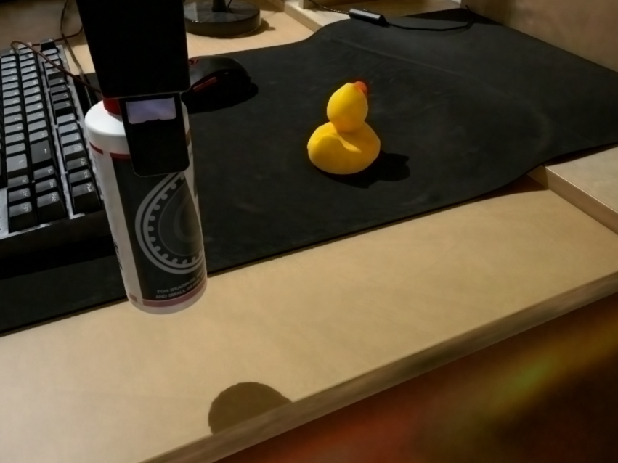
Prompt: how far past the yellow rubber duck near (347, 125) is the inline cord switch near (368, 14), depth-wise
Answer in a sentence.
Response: Depth-wise, the inline cord switch near (368, 14) exceeds the yellow rubber duck near (347, 125) by 27.7cm.

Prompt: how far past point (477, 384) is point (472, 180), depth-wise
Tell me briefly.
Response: Depth-wise, point (472, 180) exceeds point (477, 384) by 6.7cm.

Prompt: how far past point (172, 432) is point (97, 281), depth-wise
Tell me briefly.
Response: Depth-wise, point (97, 281) exceeds point (172, 432) by 8.3cm.

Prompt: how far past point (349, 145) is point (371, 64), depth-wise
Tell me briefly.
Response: Depth-wise, point (371, 64) exceeds point (349, 145) by 18.2cm.

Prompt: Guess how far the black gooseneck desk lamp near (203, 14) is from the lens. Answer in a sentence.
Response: From the viewpoint of this photo, the black gooseneck desk lamp near (203, 14) is 79.1cm away.

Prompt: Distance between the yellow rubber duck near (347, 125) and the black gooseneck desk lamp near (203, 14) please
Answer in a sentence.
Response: A string stretched from the yellow rubber duck near (347, 125) to the black gooseneck desk lamp near (203, 14) would measure 43.1cm.

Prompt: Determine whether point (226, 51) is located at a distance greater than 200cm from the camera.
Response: No.

